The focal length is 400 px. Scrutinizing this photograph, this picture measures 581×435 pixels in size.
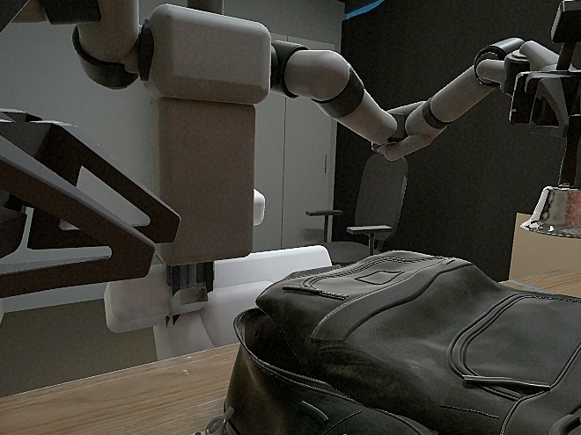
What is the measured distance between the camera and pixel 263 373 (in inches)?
11.58

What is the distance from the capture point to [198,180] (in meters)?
0.66

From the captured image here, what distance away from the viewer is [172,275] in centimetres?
78.9

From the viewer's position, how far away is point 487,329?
0.34 metres

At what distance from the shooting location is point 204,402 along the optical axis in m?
0.44

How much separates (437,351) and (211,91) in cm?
49.8

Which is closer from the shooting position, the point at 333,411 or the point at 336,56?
the point at 333,411

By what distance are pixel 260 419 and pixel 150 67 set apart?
1.668ft

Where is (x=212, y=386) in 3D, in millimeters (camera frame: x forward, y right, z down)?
(467, -91, 197)

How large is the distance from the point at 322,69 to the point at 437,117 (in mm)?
254

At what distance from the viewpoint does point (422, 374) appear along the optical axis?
268mm

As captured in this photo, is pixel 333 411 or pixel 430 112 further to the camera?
pixel 430 112

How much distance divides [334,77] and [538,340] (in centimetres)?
47.6

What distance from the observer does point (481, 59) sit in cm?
61.0

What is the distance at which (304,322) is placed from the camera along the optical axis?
320 millimetres

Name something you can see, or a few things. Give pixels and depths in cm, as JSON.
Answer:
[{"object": "silver hand bell", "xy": [564, 201], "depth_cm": 41.4}]

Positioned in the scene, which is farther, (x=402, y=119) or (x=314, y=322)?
(x=402, y=119)

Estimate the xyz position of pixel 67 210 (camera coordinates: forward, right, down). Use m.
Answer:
(0.147, -0.083, -0.003)
